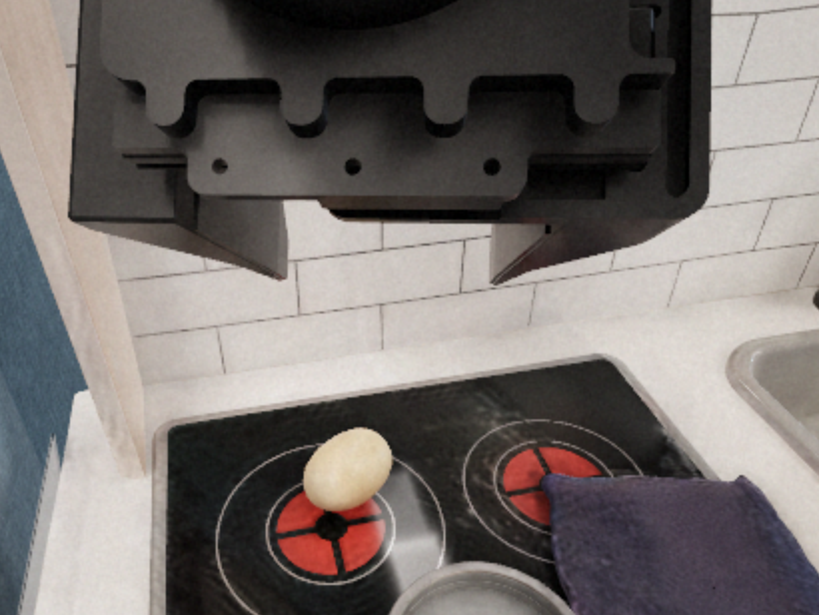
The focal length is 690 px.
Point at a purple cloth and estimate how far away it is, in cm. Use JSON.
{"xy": [736, 610], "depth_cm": 27.1}
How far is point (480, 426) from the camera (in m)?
0.36
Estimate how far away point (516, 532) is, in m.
0.31
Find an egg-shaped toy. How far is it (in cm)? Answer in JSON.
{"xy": [354, 454], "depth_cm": 30.8}
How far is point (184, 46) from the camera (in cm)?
9.8
